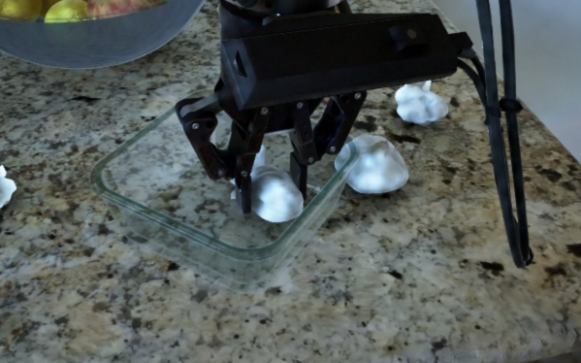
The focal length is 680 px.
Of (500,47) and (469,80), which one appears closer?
(469,80)

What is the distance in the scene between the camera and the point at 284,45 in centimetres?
36.5

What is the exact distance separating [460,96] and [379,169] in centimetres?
20.0

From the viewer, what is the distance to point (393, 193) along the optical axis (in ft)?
1.920

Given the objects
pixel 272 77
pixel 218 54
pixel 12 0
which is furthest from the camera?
pixel 218 54

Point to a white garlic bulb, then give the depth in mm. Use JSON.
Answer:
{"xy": [412, 105], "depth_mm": 646}

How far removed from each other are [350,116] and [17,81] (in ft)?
1.255

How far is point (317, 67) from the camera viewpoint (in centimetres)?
36.3

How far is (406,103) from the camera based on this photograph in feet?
2.130

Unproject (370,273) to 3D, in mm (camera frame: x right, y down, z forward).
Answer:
(60, 69, 513)

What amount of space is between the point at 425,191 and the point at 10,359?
351mm

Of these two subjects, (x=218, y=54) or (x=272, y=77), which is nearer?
(x=272, y=77)

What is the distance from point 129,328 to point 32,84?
1.117ft

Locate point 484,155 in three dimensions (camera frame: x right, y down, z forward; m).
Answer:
(0.181, -0.024, 0.632)

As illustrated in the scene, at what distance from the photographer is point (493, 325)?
47.8 centimetres

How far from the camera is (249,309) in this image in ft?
1.581

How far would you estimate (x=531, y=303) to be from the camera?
1.626 ft

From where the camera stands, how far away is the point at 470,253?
0.533 m
